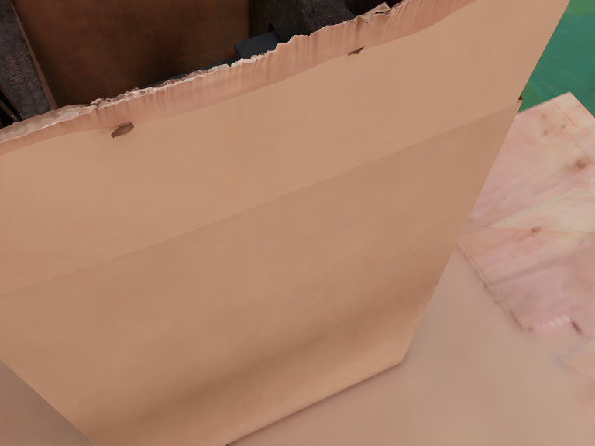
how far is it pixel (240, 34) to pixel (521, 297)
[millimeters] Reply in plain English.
~615 millimetres
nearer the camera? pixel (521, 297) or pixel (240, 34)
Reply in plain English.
Going with pixel (240, 34).
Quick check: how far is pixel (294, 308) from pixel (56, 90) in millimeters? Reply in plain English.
314 millimetres
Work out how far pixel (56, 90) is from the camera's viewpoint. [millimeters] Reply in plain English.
Maybe 620 millimetres.
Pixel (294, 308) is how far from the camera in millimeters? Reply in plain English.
Its depth is about 578 millimetres.
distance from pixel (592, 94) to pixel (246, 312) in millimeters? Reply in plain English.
roughly 1226 millimetres
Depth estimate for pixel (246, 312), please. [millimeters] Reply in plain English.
Pixel (246, 312) sits about 536 millimetres away.
